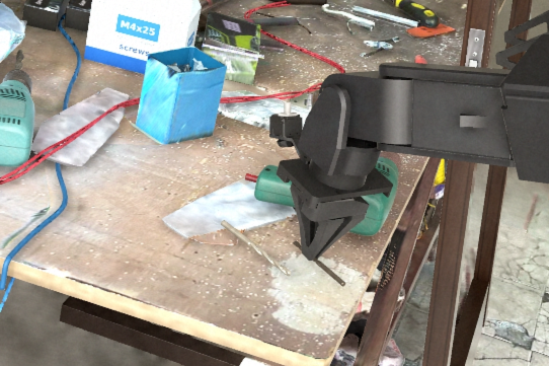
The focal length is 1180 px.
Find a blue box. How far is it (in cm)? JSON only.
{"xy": [179, 91], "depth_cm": 135.4}
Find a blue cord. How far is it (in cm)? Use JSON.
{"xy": [62, 208], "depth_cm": 119.0}
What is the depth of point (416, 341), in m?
2.68
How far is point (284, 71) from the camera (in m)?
1.67
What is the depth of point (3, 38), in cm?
139.4
